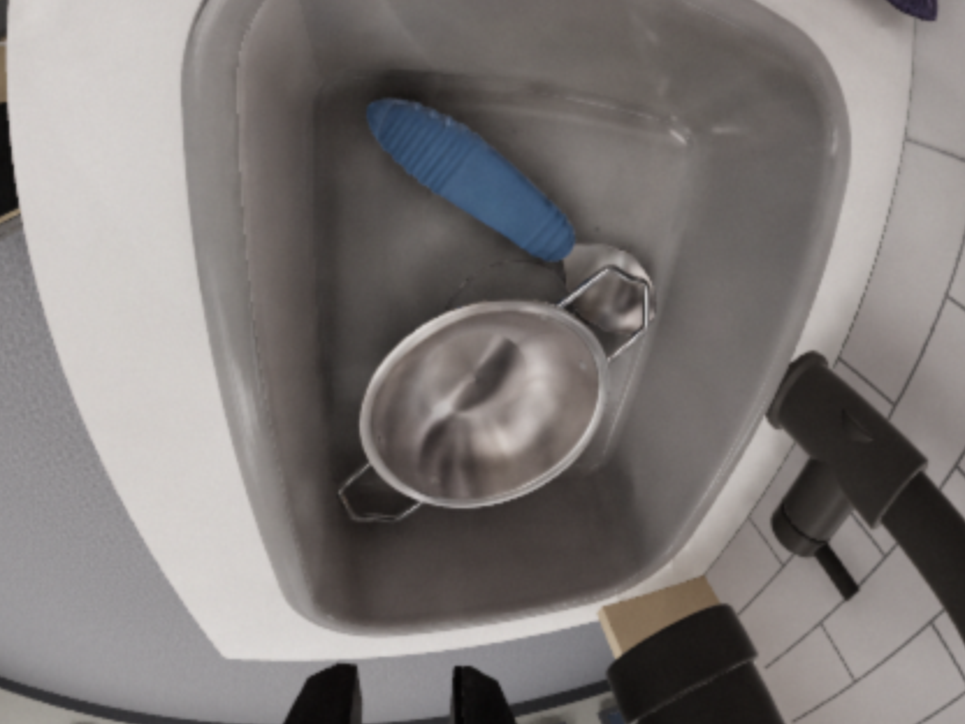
Compute the up-down displacement of the blue handled metal spoon seen at [516, 214] from the gripper's pointing axis in the tool frame. Up by 4.4 inches.
Compute the up-down displacement of the tap lever seen at [813, 546] from the gripper's pointing axis in the tool frame. Up by 0.1 inches.
Compute the up-down displacement of point [724, 323] from the gripper's pointing axis in the tool frame. Up by 3.0 inches.
Compute the up-down displacement of point [274, 490] from the gripper's pointing axis in the tool frame. Up by 1.4 inches.
Compute the up-down displacement of the silver metal container seen at [523, 367] from the gripper's pointing axis in the tool frame. Up by 1.9 inches.
Compute the up-down displacement of point [550, 68] from the gripper's pointing axis in the tool frame. Up by 6.2 inches.
Approach-axis distance from fingertips to the blue handled metal spoon seen at [516, 214], please. 3.2 inches.
